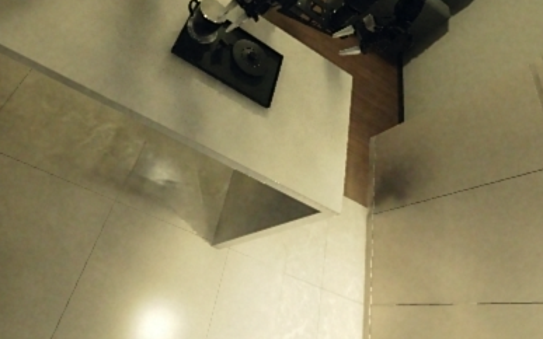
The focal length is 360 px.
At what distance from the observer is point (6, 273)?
133.9cm

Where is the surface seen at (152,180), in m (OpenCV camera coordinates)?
(-0.603, 0.036, 1.760)

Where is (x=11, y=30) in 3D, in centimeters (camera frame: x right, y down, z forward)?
(-62.5, -33.4, 77.2)

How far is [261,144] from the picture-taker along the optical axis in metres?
1.107

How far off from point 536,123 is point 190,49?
170.1 cm

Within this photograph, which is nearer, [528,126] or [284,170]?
[284,170]

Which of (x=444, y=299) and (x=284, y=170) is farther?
(x=444, y=299)

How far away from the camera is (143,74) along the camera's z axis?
0.942 meters

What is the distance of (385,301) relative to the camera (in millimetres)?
2184

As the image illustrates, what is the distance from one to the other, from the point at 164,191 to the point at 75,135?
1.625 feet

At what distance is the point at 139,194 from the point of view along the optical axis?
170.6 centimetres

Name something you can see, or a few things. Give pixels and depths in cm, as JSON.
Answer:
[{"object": "black cup", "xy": [209, 9], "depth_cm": 106.5}, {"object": "black tray", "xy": [263, 95], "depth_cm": 116.4}]

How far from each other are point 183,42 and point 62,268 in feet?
3.424

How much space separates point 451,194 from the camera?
6.863 ft

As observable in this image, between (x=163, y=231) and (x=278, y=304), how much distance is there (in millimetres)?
704

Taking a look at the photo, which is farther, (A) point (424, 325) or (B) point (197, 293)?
(A) point (424, 325)

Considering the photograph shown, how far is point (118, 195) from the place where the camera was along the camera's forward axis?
1.648 m

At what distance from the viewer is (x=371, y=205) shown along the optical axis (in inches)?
100.61
